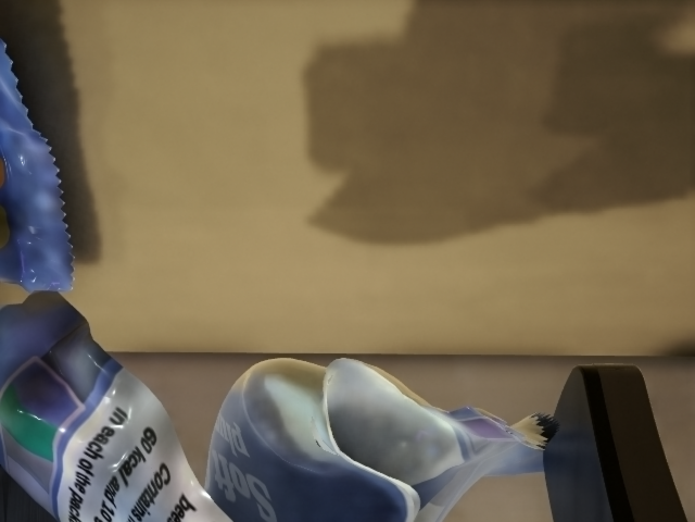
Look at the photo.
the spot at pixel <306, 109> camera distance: 13.6 cm
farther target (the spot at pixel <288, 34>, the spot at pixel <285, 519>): the spot at pixel <288, 34>
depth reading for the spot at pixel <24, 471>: 6.8 cm
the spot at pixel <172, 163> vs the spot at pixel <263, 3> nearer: the spot at pixel <263, 3>
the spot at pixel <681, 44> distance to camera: 12.7 cm
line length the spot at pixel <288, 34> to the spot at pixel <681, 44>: 6.5 cm
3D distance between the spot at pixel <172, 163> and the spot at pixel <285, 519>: 9.2 cm
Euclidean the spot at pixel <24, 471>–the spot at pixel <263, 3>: 8.1 cm
